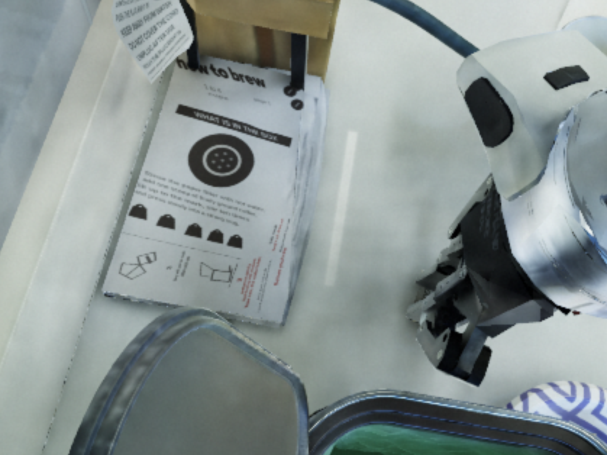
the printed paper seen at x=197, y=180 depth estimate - 434 mm
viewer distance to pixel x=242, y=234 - 422 mm
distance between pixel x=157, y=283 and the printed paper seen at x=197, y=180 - 82 mm
